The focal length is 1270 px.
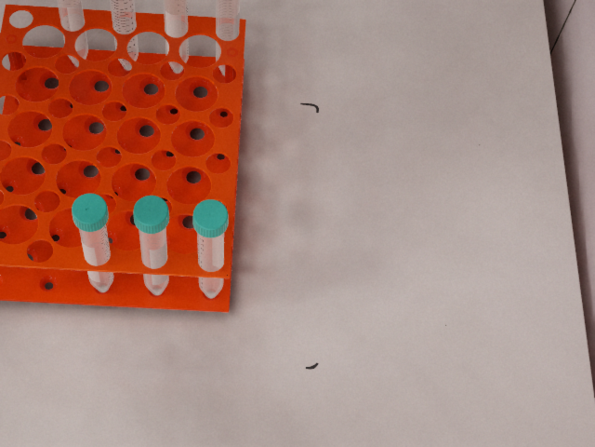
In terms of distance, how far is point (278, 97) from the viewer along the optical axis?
37.32 inches

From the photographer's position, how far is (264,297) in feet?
2.850

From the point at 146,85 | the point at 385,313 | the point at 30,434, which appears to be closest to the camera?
the point at 30,434

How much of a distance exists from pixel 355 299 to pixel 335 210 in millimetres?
70

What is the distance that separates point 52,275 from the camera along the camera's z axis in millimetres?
856

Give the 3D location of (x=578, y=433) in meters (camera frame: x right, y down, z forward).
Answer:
(0.185, 0.138, 0.835)

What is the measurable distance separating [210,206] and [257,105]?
19.7cm

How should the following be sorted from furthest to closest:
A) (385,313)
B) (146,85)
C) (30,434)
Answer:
1. (146,85)
2. (385,313)
3. (30,434)

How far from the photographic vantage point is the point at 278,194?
90.8cm

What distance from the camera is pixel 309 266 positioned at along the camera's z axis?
88.2 cm

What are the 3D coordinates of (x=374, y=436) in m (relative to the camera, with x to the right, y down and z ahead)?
(0.050, 0.138, 0.826)

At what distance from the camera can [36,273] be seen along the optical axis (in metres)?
0.856

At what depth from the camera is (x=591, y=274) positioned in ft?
2.948

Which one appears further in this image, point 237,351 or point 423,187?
point 423,187

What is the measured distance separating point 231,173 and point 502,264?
203mm

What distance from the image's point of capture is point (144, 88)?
0.945 meters

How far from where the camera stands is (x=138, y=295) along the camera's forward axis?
0.853 meters

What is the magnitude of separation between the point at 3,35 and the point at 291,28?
22.1 centimetres

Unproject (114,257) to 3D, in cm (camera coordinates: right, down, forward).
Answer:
(-11.7, 2.2, 81.2)

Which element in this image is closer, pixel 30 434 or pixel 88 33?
pixel 30 434

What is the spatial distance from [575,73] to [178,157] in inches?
12.73

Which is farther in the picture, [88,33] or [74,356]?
[88,33]

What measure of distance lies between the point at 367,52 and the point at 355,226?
0.499 feet
